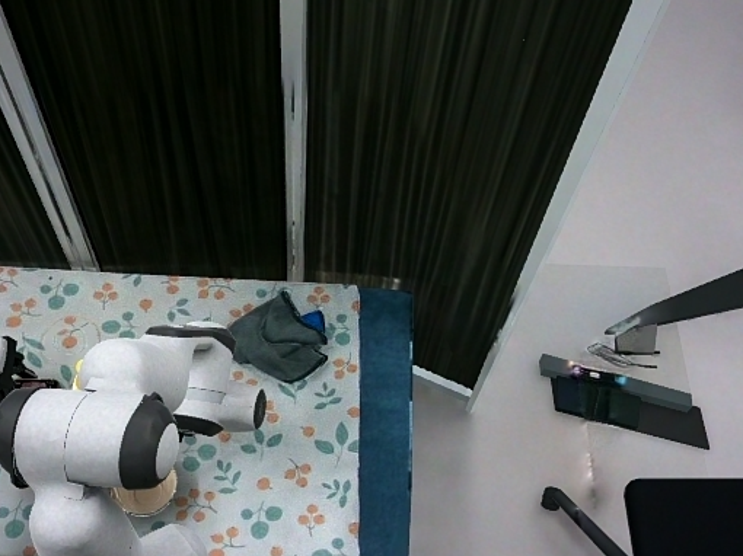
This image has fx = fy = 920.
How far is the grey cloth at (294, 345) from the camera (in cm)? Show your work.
Physical size ≈ 20.1 cm
Edges: (241, 316), (324, 362)
Size in the image = √((324 − 241)² + (362 − 316)²) = 95 px
Distance from the camera = focal length × physical size / size in the image = 920 × 20.1 / 95 = 194.7 cm
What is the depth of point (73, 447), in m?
1.055
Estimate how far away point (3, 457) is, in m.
1.075
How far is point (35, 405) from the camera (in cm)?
107.7
